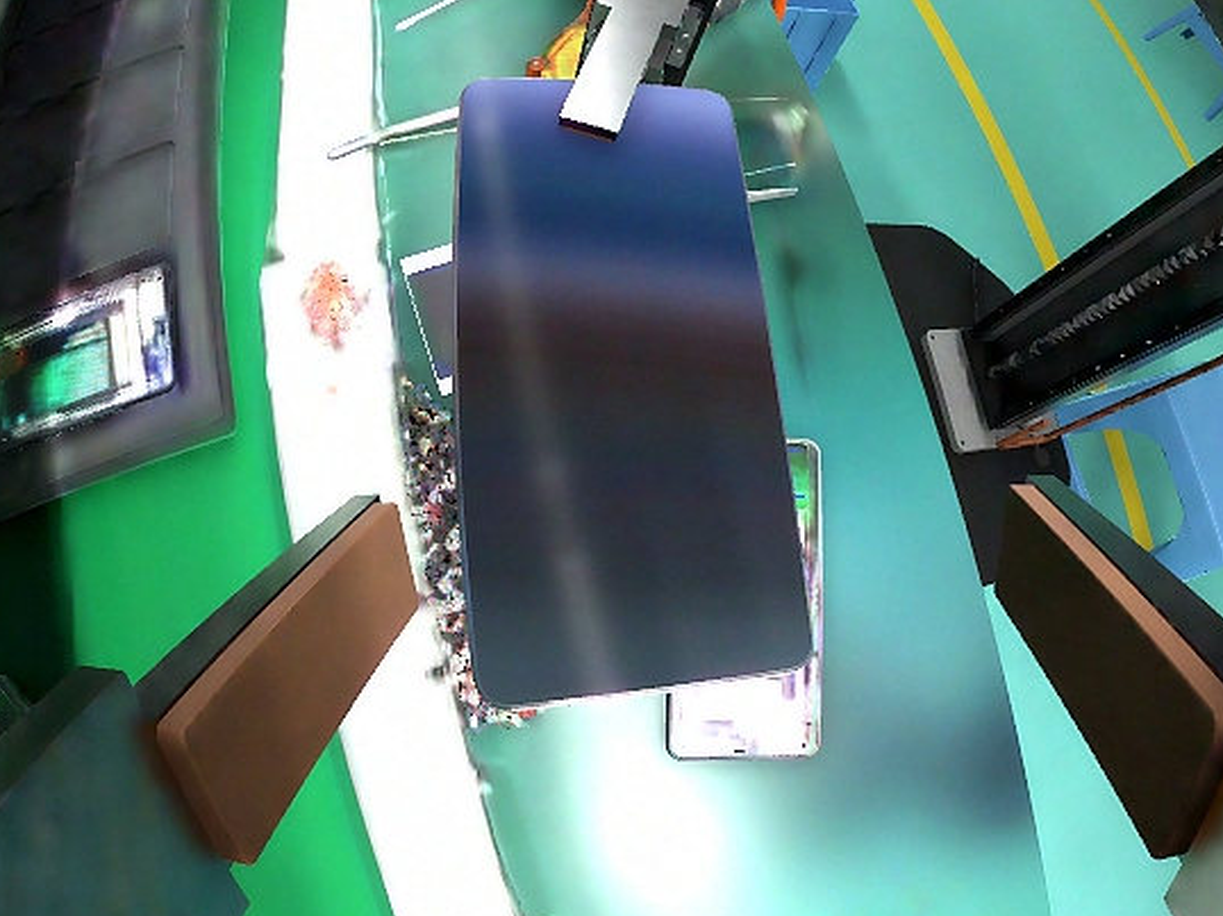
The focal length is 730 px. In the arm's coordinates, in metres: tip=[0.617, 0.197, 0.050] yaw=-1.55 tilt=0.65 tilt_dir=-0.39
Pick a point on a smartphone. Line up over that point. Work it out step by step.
Smartphone: at (644, 546)
Going straight down, the gripper lands at: (616, 599)
Gap right in the picture ≈ 0.006 m
Gap up in the picture ≈ 0.012 m
Picture right, in the arm's axes = (cos(yaw), sin(yaw)) = (cos(-1.55), sin(-1.55)) = (0.021, -1.000)
Picture up, in the arm's axes = (-sin(yaw), cos(yaw)) = (1.000, 0.021)
Move = gap right × picture right + gap up × picture up = 0.006 × (0.021, -1.000) + 0.012 × (1.000, 0.021) = (0.012, -0.006) m
Target = tip + move = (0.617, 0.197) + (0.012, -0.006) = (0.629, 0.191) m
Distance to move = √(0.012² + (-0.006)²) = 0.013 m
Lined up already (within 0.02 m)? 0.013 < 0.02, so yes
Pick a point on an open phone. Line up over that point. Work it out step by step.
Open phone: at (119, 362)
Going straight down, the gripper lands at: (616, 599)
Gap right in the picture ≈ -0.256 m
Gap up in the picture ≈ 0.135 m
Picture right, in the arm's axes = (cos(yaw), sin(yaw)) = (cos(-1.55), sin(-1.55)) = (0.021, -1.000)
Picture up, in the arm's axes = (-sin(yaw), cos(yaw)) = (1.000, 0.021)
Move = gap right × picture right + gap up × picture up = -0.256 × (0.021, -1.000) + 0.135 × (1.000, 0.021) = (0.130, 0.259) m
Target = tip + move = (0.617, 0.197) + (0.130, 0.259) = (0.747, 0.456) m
Distance to move = √(0.130² + 0.259²) = 0.290 m
Lined up already (within 0.02 m)? 0.290 ≥ 0.02, so no
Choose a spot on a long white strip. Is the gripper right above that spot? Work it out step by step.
Long white strip: at (342, 103)
Going straight down, the gripper lands at: (616, 599)
Gap right in the picture ≈ -0.155 m
Gap up in the picture ≈ 0.311 m
Picture right, in the arm's axes = (cos(yaw), sin(yaw)) = (cos(-1.55), sin(-1.55)) = (0.021, -1.000)
Picture up, in the arm's axes = (-sin(yaw), cos(yaw)) = (1.000, 0.021)
Move = gap right × picture right + gap up × picture up = -0.155 × (0.021, -1.000) + 0.311 × (1.000, 0.021) = (0.308, 0.162) m
Target = tip + move = (0.617, 0.197) + (0.308, 0.162) = (0.925, 0.359) m
Distance to move = √(0.308² + 0.162²) = 0.348 m
Lined up (within 0.02 m)? 0.348 ≥ 0.02, so no
